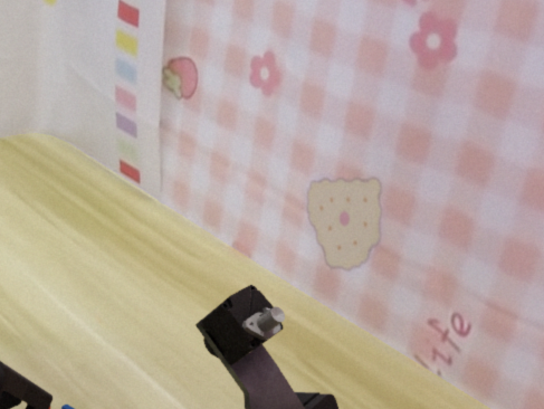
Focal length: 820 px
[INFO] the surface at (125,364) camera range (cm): 56
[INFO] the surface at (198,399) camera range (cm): 54
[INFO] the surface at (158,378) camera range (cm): 55
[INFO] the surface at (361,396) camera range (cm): 57
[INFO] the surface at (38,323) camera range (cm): 59
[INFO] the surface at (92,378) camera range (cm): 54
